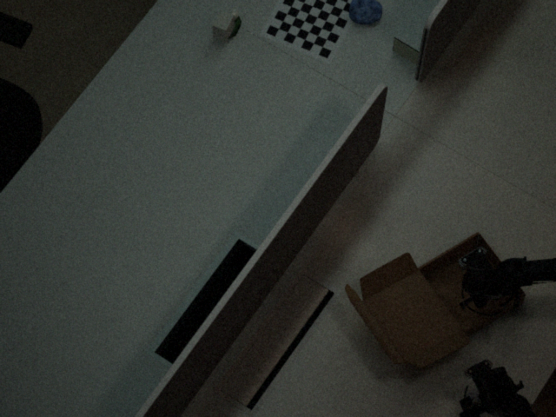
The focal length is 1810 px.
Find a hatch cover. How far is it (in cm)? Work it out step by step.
Position in the image: (292, 313)
Opposite edges: (233, 398), (316, 282)
Apparent size = √((316 − 233)² + (398 − 282)²) = 143 px
Physical size ≈ 36.9 cm
Depth = focal length × physical size ÷ apparent size = 1810 × 36.9 ÷ 143 = 467.1 cm
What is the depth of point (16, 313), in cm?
452.1
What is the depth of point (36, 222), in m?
4.63
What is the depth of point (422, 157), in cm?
472.2
